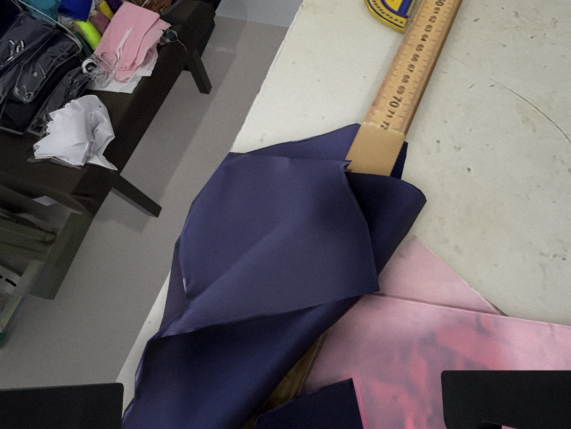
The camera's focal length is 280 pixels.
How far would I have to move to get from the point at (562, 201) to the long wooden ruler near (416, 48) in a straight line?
13.3 cm.
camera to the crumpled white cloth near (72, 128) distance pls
82.3 cm.
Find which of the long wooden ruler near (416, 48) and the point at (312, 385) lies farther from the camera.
The long wooden ruler near (416, 48).
